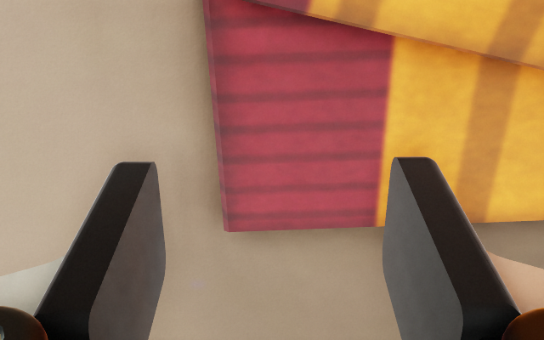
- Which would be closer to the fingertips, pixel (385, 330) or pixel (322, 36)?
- pixel (322, 36)
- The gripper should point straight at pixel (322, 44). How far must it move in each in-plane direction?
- 0.8 centimetres right and 2.3 centimetres up
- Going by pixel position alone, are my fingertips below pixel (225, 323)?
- no
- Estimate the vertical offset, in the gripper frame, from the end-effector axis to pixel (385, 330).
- 5.6 centimetres down
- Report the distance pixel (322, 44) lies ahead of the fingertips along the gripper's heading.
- 1.6 centimetres
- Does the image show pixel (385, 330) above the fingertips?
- no
